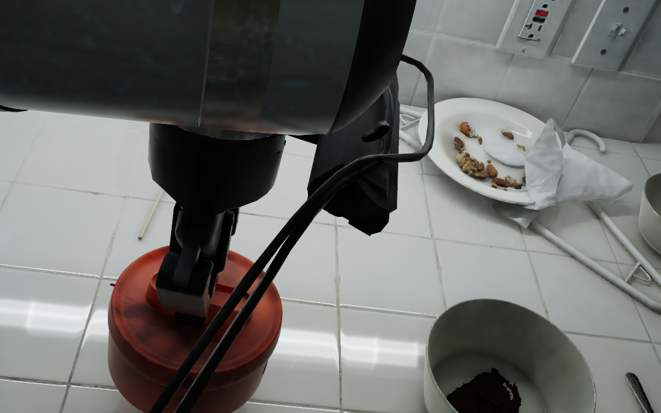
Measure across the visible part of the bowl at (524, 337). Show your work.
Real size ~ 13.6 cm
Edge pixels: (424, 355), (582, 355)
Size in the image = 582 - 424 = 158 px
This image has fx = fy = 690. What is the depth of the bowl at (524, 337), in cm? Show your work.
Distance from the camera = focal length * real size / size in the image = 690 * 13.6 / 158 = 59.4 cm
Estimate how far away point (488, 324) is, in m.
0.629
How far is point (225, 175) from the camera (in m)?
0.364
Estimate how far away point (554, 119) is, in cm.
96.5
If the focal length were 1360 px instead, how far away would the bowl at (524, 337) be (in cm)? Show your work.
Distance from the camera = focal length * real size / size in the image = 1360 * 13.6 / 158 = 117.1 cm
